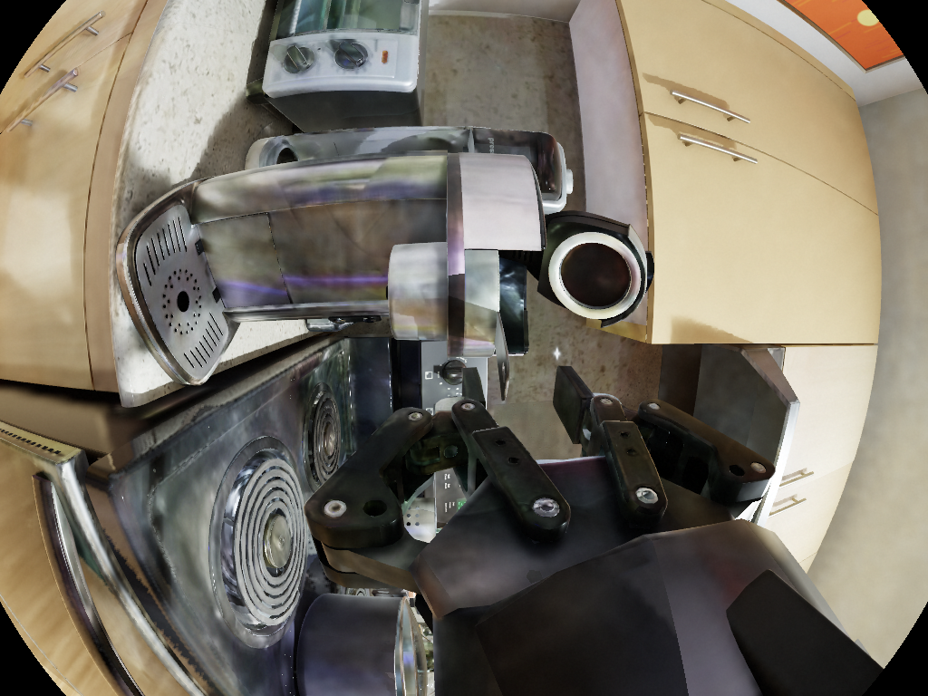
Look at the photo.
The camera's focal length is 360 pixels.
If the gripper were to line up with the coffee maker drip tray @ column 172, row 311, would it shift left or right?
Left
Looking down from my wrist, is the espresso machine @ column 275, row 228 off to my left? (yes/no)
Yes
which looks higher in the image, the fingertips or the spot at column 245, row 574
The fingertips
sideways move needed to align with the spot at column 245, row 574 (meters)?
Left: 0.221 meters
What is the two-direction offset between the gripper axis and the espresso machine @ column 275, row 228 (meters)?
Left: 0.176 meters; up: 0.081 meters
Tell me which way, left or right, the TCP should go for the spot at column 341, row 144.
Left
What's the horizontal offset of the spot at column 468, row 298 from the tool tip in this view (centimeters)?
Left: 1.9 centimeters
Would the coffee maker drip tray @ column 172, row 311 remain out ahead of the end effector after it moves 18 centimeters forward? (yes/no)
No
